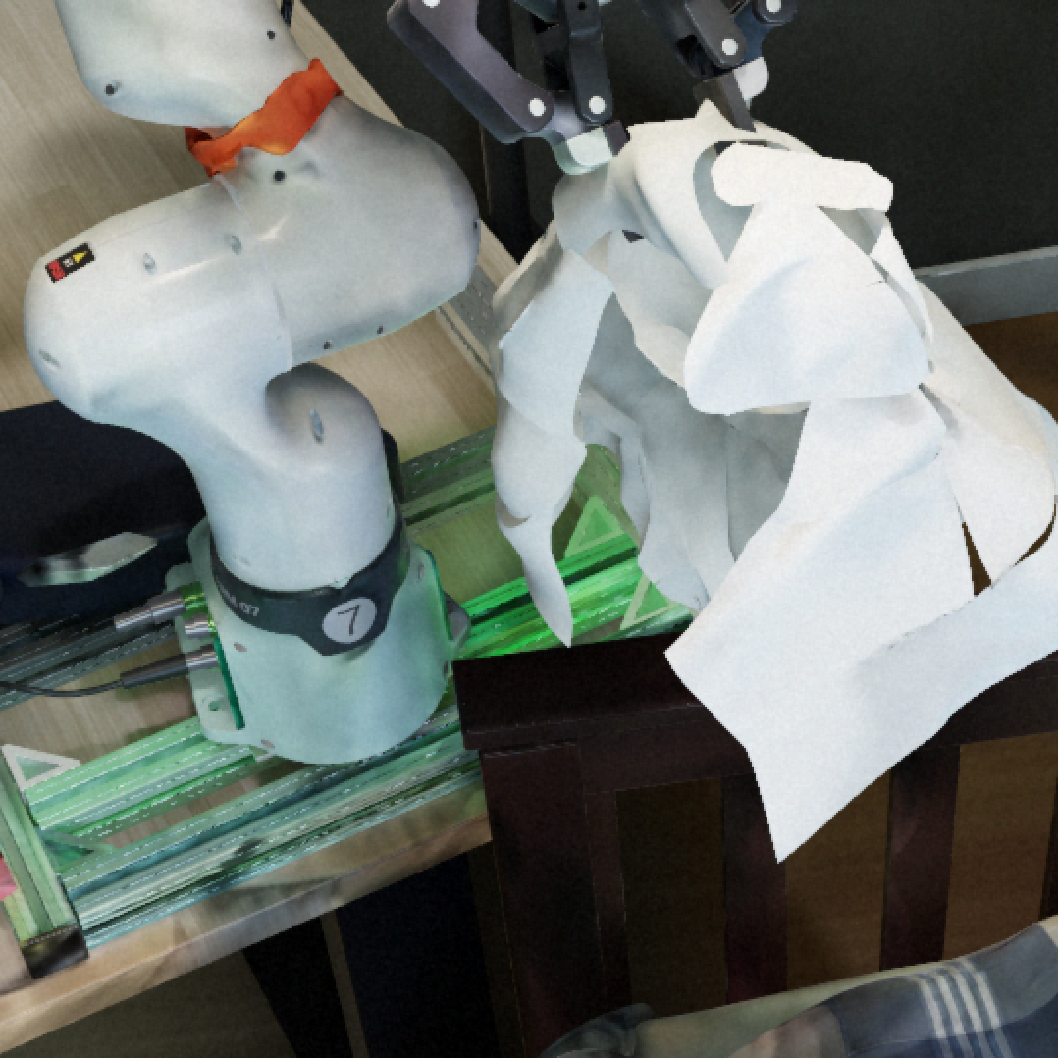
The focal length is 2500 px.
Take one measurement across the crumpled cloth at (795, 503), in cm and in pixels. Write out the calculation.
Actual span ≈ 23.2 cm
Opposite edges: (555, 188), (954, 712)
Span in pixels = √((954 - 555)² + (712 - 188)²) = 659 px
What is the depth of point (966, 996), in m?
1.468
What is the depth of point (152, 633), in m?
1.712
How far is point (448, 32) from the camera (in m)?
0.770
